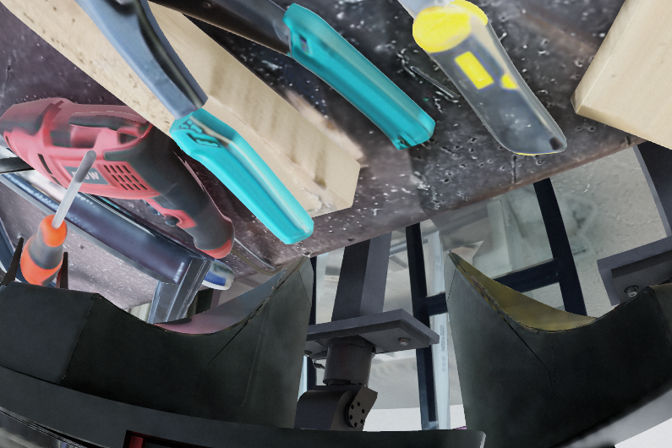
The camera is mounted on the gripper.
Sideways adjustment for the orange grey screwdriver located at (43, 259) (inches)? It's 8.4 in to the left.
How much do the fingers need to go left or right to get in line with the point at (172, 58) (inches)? Roughly 4.4 in to the left for the point at (172, 58).
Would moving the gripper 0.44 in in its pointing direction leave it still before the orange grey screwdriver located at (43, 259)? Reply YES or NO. YES
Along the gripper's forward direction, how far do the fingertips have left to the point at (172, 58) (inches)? Roughly 4.1 in.
